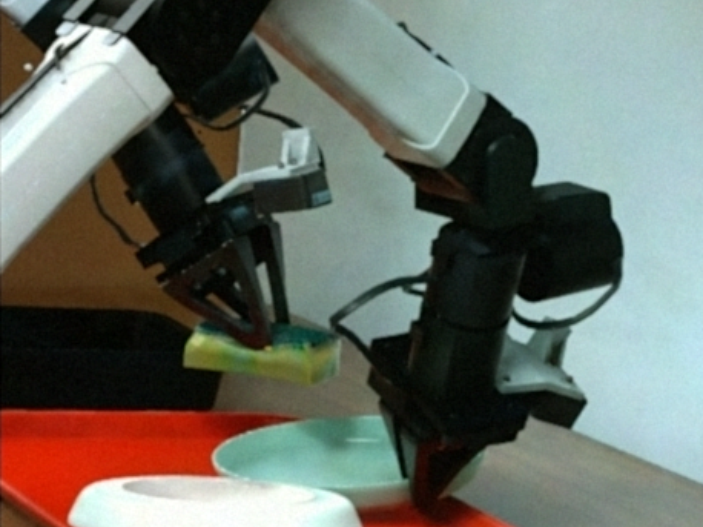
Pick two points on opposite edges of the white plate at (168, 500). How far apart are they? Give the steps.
Real size ~ 17.5 cm
Opposite edges: (74, 507), (357, 519)
Size in the image = sqrt((357 - 74)**2 + (519 - 507)**2) = 283 px
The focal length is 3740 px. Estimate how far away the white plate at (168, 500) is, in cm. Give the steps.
Distance = focal length * real size / size in the image = 3740 * 17.5 / 283 = 231.3 cm
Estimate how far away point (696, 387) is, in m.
2.717
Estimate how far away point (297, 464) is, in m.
2.553
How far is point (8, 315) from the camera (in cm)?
287.9
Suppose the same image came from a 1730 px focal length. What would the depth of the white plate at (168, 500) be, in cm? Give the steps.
Distance = focal length * real size / size in the image = 1730 * 17.5 / 283 = 107.0 cm
